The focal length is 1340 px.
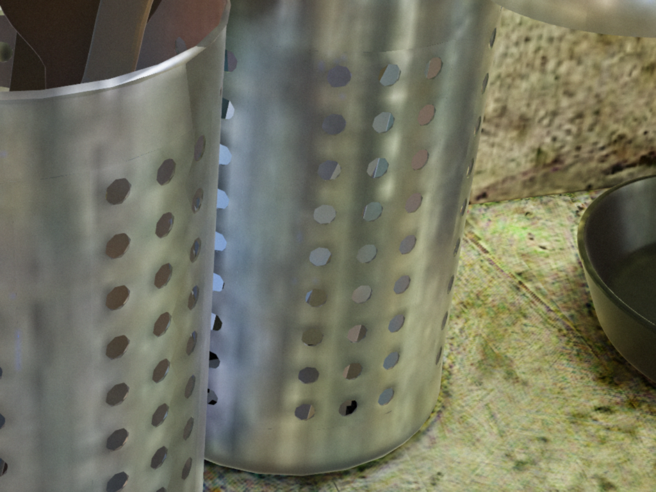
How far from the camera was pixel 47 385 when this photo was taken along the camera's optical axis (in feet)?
1.081

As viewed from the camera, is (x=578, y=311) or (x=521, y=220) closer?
(x=578, y=311)

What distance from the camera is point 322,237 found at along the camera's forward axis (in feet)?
1.324

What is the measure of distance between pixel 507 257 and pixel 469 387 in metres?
0.098

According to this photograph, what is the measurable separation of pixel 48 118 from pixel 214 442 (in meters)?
0.185

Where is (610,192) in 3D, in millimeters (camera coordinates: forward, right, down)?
(581, 122, -23)

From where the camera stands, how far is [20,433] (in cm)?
33.4

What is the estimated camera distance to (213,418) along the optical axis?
1.461ft

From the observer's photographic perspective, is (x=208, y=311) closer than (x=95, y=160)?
No

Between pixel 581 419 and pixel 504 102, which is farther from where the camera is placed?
pixel 504 102

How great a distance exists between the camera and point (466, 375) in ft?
1.692

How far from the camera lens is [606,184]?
65.0cm

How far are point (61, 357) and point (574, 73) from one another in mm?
347

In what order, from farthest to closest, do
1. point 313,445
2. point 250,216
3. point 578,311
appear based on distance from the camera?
point 578,311
point 313,445
point 250,216

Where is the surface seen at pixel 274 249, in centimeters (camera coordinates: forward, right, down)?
(40.6, -1.6, 0.1)

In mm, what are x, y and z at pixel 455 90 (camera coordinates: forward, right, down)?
(398, 38, -46)

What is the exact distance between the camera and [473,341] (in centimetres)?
53.5

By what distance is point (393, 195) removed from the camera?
0.404 meters

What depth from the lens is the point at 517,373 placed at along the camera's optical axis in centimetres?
51.9

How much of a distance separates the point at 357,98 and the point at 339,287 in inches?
2.55

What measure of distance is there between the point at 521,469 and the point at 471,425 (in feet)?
0.090

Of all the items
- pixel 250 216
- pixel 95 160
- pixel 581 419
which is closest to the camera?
pixel 95 160

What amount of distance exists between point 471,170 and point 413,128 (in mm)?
49
